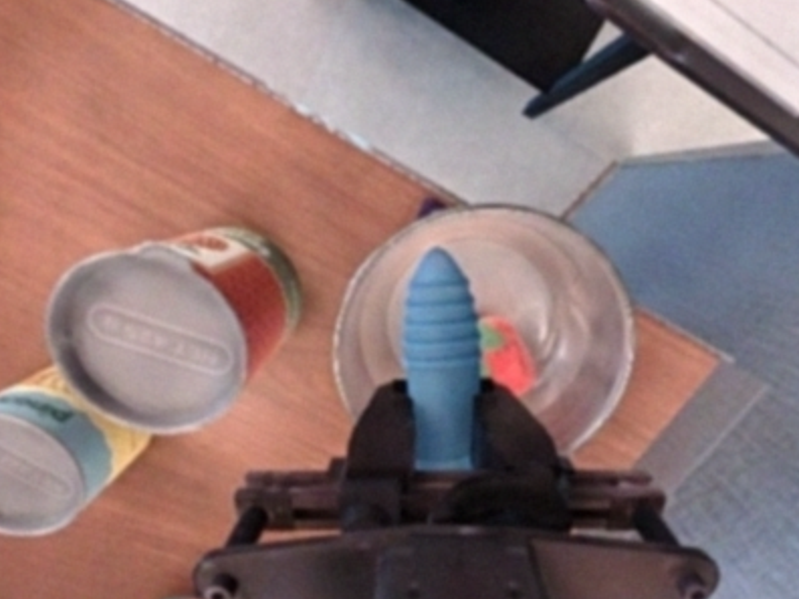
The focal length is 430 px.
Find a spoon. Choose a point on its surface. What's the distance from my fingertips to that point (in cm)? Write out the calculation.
Where the fingertips would meet: pixel (443, 415), depth ~ 14.6 cm
Spoon: pixel (440, 442), depth ~ 13.1 cm
Ahead = object depth - fingertip depth = 13.1 - 14.6 = -1.5 cm
Right of the fingertips ~ -0.1 cm
Down from the fingertips ~ 0.7 cm
Straight-line distance = sqrt(ahead**2 + right**2 + down**2) = sqrt((-1.5)**2 + (-0.1)**2 + 0.7**2) = 1.7 cm
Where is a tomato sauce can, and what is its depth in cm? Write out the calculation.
Position in the image: (196, 307)
Edges: (159, 242), (197, 429)
Size in the image = sqrt((197 - 159)**2 + (429 - 242)**2) = 191 px
Physical size ~ 6.6 cm
Depth = focal length * physical size / size in the image = 430 * 6.6 / 191 = 14.9 cm
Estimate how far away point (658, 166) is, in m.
0.723
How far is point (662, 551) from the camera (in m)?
0.082
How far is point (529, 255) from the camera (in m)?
0.202
